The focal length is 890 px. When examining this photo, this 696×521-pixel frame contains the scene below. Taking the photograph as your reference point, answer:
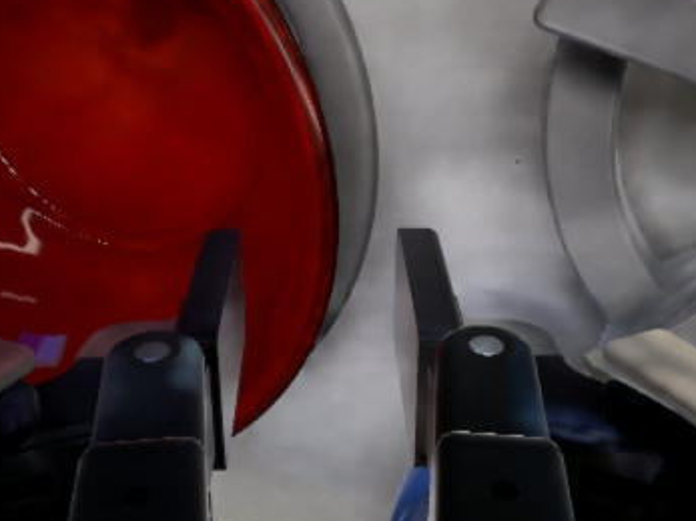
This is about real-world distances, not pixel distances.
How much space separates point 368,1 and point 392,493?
0.408 feet

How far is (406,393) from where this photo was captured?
13.6 centimetres

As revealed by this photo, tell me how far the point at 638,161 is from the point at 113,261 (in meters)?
0.144

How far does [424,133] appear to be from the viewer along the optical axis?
183 millimetres

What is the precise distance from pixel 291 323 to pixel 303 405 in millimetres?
46

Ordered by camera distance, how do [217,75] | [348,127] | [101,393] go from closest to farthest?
[101,393] → [348,127] → [217,75]

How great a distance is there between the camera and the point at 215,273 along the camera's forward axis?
0.430 ft

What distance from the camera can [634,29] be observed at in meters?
0.141

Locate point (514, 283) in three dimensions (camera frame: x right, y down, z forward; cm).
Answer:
(3.6, 0.5, 19.5)

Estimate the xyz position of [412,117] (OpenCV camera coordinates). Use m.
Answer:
(0.013, -0.029, 0.182)

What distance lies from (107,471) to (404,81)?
0.382 ft

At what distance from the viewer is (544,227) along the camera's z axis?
187 millimetres

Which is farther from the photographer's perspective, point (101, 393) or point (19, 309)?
point (19, 309)

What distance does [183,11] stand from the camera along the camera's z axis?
20.9 cm

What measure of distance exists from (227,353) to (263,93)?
0.098 metres

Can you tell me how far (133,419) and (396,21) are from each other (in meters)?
0.106

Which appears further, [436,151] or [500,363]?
[436,151]

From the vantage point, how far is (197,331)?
0.116 metres

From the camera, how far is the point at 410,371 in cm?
12.9

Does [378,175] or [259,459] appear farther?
[259,459]

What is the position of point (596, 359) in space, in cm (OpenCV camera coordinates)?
(2.9, 1.2, 10.6)

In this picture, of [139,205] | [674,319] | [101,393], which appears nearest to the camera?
[101,393]

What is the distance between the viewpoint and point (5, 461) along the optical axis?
9.9cm
